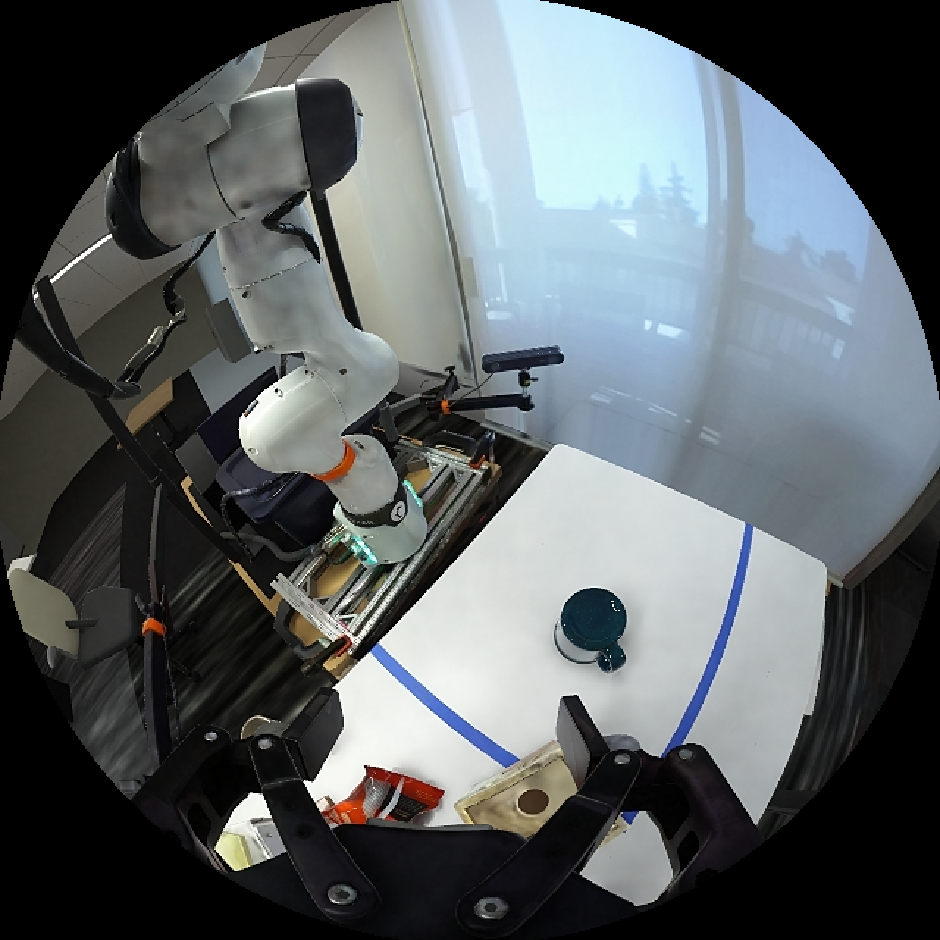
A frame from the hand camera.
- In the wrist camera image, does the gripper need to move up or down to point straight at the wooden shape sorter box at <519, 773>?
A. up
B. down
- B.
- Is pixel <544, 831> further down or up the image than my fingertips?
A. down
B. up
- A.
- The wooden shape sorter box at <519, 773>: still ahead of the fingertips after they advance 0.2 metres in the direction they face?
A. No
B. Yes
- A.
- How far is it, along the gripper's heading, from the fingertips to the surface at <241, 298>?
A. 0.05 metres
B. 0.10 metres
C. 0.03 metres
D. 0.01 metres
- B.
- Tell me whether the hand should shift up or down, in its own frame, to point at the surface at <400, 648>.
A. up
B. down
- B.
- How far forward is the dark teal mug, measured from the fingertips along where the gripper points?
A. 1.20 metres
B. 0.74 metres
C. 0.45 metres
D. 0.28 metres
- D.
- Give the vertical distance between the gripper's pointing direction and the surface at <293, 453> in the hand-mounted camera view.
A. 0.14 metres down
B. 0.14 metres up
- B.
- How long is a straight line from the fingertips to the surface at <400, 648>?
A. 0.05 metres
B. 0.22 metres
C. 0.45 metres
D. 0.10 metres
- C.
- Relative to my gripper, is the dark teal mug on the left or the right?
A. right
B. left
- A.
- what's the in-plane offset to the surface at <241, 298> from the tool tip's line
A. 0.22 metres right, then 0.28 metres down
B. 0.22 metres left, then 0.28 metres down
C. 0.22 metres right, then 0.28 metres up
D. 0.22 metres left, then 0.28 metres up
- D.
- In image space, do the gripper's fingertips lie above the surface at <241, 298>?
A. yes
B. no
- B.
